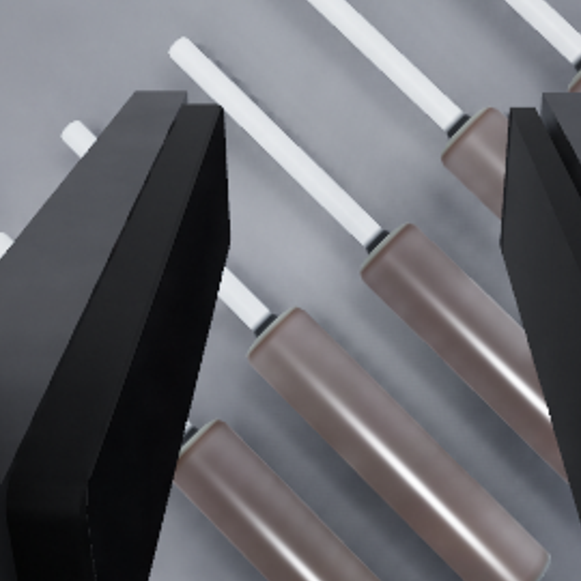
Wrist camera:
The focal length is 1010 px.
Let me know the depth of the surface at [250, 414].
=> From the lens, the surface at [250, 414] is about 146mm away.
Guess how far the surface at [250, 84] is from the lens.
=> The camera depth at the surface at [250, 84] is 143mm.
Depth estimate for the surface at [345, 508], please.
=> The image puts the surface at [345, 508] at a depth of 145mm.
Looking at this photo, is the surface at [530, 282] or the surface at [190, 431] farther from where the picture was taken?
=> Of the surface at [530, 282] and the surface at [190, 431], the more remote from the camera is the surface at [190, 431].
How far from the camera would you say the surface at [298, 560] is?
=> The estimated depth of the surface at [298, 560] from the camera is 136mm.
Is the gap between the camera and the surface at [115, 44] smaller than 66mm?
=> nope
